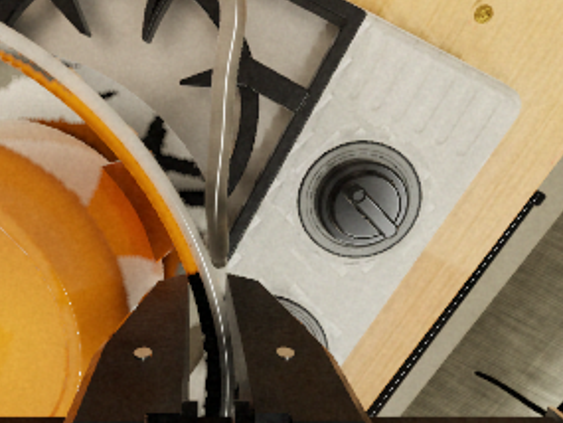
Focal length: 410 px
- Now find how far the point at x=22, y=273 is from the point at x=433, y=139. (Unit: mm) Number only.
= 161
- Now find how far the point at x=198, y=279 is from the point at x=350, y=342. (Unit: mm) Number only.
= 149
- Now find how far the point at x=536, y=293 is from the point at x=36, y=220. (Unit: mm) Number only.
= 1137
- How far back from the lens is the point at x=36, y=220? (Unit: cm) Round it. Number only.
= 7
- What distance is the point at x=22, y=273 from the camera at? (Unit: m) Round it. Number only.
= 0.07
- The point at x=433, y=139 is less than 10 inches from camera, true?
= Yes.
